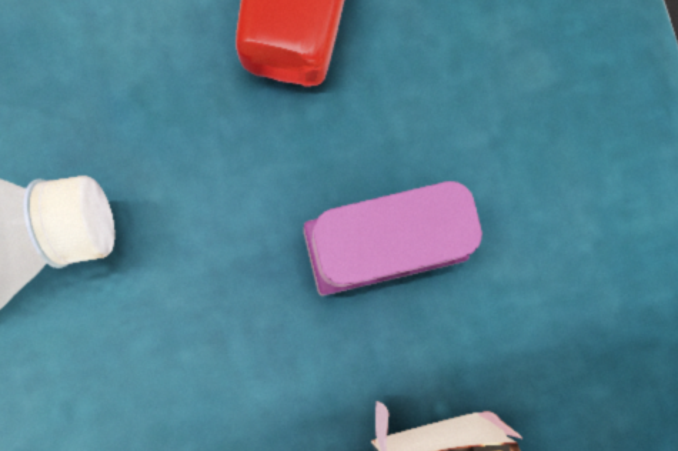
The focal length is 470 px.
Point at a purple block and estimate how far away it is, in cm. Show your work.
Position in the image: (376, 241)
Opposite edges: (309, 256), (478, 216)
Apparent size = sqrt((478 - 309)**2 + (256 - 216)**2) = 174 px
Real size ~ 6.8 cm
Depth = focal length * real size / apparent size = 470 * 6.8 / 174 = 18.4 cm
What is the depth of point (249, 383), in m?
0.215
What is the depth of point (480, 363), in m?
0.215
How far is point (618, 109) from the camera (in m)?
0.220
